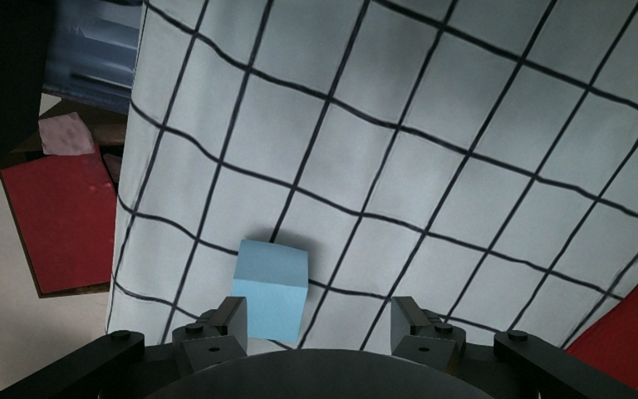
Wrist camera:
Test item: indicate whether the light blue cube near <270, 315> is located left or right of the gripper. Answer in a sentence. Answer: To center on the light blue cube near <270, 315>, the arm must translate left.
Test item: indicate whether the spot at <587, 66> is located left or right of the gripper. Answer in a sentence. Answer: To center on the spot at <587, 66>, the arm must translate right.
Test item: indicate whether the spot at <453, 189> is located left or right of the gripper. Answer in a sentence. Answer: To center on the spot at <453, 189>, the arm must translate right.
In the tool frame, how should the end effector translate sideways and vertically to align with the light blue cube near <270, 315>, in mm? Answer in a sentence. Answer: Move the gripper 24 mm to the left and 17 mm down.
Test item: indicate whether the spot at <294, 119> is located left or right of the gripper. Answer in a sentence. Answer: To center on the spot at <294, 119>, the arm must translate left.
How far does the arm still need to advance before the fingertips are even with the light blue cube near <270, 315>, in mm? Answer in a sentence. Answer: The remaining forward travel before the fingers are even with the light blue cube near <270, 315> is 69 mm.
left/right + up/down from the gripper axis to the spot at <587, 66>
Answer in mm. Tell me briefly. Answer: Shift 123 mm to the right and 101 mm up.
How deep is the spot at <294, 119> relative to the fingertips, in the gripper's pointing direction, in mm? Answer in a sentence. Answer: The approach-axis offset between the TCP and the spot at <294, 119> is 65 mm.
